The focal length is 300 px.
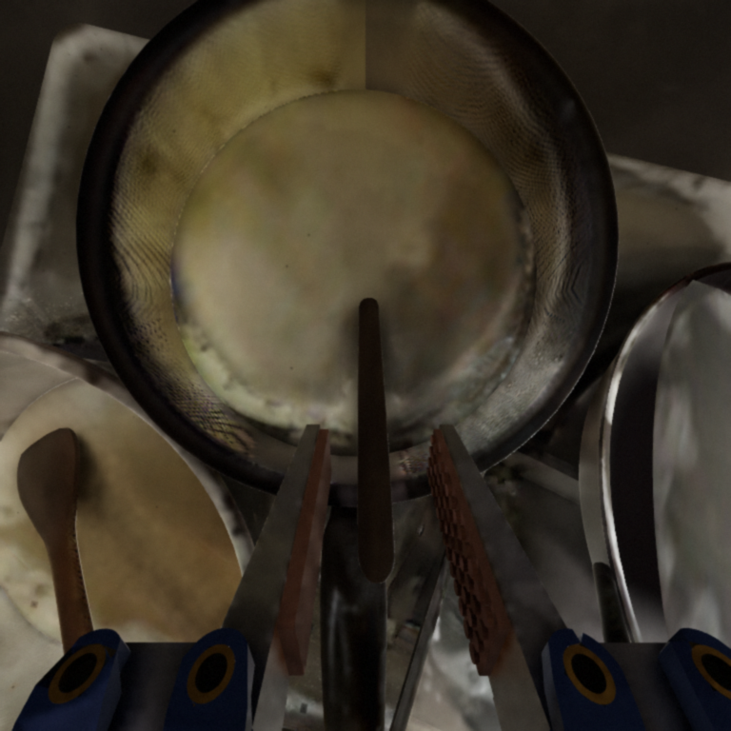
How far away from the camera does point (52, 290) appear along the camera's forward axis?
0.237 metres

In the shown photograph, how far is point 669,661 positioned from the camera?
0.043 metres

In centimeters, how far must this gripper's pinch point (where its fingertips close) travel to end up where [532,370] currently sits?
9.0

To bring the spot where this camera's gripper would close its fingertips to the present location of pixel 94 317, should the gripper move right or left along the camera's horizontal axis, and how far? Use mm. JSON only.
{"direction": "left", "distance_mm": 115}

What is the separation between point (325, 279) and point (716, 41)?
23.0 cm

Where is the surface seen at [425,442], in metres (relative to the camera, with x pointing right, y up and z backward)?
(0.034, -0.043, -0.164)

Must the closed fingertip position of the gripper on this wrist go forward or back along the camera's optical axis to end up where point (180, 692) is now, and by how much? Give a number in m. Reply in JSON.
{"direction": "back", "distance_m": 0.062}

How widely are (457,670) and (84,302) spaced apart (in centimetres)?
38.9

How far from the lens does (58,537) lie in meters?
0.185

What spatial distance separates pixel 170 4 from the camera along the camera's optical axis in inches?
7.56

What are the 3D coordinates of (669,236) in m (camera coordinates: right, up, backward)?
(0.245, 0.104, -0.239)

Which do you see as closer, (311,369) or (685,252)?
(311,369)

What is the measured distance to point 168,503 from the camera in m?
0.222

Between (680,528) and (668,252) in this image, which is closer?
(680,528)

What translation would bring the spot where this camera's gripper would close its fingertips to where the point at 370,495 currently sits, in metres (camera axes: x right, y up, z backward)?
(-0.003, -0.021, -0.014)

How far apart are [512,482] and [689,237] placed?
0.799 ft

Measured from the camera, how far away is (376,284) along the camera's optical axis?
16.4 centimetres

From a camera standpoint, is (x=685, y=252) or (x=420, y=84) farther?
(x=685, y=252)

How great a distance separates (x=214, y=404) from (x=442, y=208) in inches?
6.37

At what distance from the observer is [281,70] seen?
146 millimetres

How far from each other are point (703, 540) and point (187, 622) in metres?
0.324

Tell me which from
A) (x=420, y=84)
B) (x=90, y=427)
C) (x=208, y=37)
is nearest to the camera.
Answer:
(x=208, y=37)

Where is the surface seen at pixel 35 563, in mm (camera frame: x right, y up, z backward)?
(-248, -149, -223)

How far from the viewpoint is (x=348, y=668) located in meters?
0.129

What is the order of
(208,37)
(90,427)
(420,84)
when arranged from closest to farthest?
(208,37), (420,84), (90,427)

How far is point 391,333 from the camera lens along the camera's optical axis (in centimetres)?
16.4

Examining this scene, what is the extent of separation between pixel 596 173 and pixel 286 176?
0.146m
